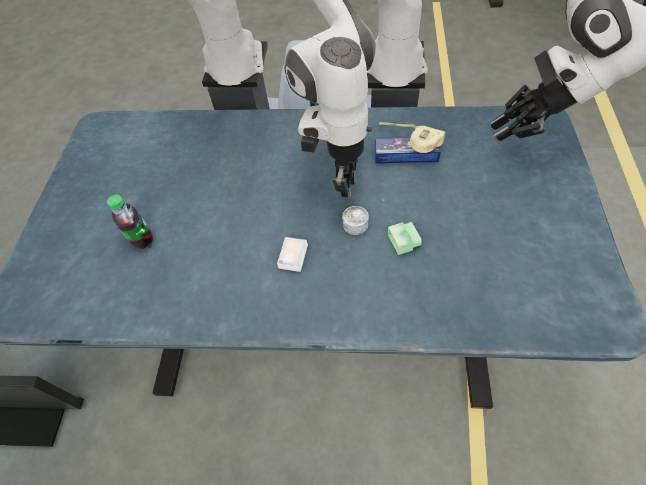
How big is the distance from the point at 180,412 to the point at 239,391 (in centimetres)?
21.7

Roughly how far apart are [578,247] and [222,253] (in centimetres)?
80.7

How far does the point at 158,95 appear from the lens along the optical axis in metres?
2.603

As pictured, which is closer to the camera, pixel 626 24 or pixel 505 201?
pixel 626 24

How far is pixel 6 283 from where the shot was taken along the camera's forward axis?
1074 millimetres

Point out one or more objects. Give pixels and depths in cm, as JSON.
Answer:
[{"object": "dark blue long box", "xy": [402, 152], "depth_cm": 116.8}, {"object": "white small box", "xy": [291, 247], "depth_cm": 105.1}, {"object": "green hollow block", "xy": [406, 242], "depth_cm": 102.8}, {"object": "soda bottle", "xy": [123, 215], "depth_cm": 100.0}, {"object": "yellow tape measure", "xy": [424, 141], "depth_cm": 113.7}]

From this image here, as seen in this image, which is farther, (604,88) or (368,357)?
(368,357)

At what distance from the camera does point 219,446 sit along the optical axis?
156.8cm

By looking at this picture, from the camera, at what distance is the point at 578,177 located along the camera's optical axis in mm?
1137

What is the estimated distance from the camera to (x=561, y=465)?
1472mm

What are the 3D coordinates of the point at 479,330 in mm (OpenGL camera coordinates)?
(318, -179, -940)

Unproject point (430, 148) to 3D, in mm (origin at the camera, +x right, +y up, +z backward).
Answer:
(266, 233, -1142)

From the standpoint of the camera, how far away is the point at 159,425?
5.307ft

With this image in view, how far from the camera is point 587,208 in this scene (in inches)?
42.73

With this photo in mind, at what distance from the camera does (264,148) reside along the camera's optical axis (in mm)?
1259

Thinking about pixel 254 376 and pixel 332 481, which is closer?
pixel 332 481

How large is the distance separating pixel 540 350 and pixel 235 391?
1110 millimetres

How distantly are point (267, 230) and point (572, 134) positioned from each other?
838 mm
